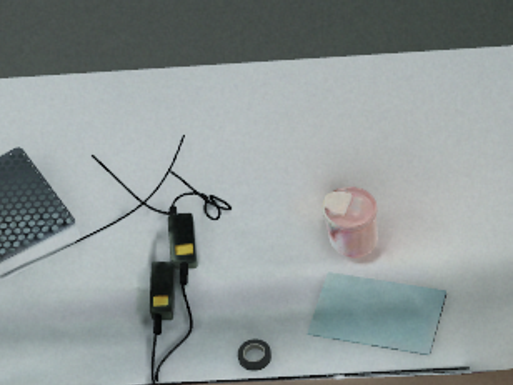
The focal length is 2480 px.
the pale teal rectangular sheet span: 0.22 metres.
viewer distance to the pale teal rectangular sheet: 4.44 metres.
